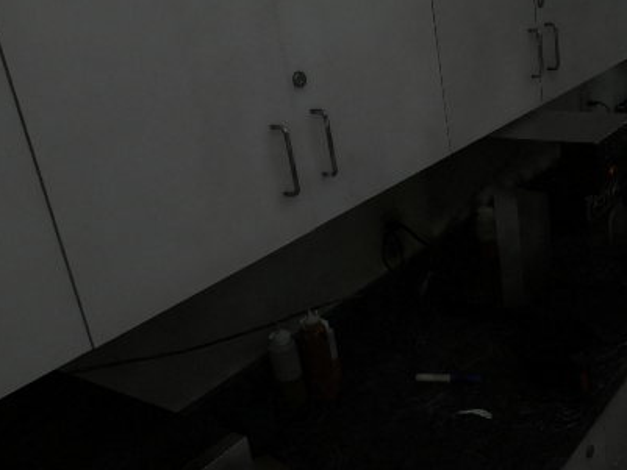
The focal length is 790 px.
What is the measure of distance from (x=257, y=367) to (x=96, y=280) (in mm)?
693

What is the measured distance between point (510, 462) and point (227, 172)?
2.268 ft

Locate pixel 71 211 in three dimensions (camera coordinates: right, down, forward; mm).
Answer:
(-271, -27, 937)

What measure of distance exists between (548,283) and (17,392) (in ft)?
3.850

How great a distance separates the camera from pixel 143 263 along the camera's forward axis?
3.328 feet

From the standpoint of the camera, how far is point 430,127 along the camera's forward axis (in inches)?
56.92

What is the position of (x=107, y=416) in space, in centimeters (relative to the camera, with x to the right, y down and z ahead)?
(-25.8, 23.0, 105.0)

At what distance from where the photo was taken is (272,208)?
3.829 ft

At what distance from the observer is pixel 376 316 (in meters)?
1.886

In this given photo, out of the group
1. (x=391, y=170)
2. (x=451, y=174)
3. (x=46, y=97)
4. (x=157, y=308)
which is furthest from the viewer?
(x=451, y=174)

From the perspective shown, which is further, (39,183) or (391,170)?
(391,170)

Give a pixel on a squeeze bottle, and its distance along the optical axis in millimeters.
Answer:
[290, 356], 1576 millimeters

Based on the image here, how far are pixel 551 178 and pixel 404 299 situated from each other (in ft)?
1.839

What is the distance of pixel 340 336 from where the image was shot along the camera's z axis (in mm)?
1794

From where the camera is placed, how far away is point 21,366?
0.917 meters

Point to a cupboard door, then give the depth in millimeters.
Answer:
(472, 46), 1524 millimeters

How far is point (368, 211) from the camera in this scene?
6.084 feet

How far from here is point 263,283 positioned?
1629mm

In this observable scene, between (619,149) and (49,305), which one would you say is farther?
(619,149)
